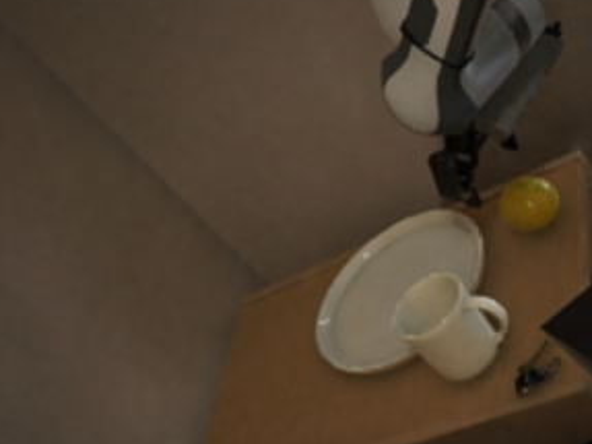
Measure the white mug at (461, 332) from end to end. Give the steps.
Real size ≈ 12.5 cm
Endpoints: (406, 291), (493, 356)
Size in the image = √((493 − 406)² + (356 − 291)²) = 109 px
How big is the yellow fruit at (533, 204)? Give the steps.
Real size ≈ 7.2 cm
Endpoints: (499, 204), (558, 204)
Size in the image = 558 − 499 = 59 px
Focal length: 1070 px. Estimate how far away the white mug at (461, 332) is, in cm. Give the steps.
Depth = focal length × real size / size in the image = 1070 × 12.5 / 109 = 122.7 cm
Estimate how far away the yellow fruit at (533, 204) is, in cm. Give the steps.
Depth = focal length × real size / size in the image = 1070 × 7.2 / 59 = 130.6 cm
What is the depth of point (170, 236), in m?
1.60
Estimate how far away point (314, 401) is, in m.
1.36
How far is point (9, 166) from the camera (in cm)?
138.2
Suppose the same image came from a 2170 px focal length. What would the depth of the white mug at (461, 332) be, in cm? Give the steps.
Depth = focal length × real size / size in the image = 2170 × 12.5 / 109 = 248.9 cm
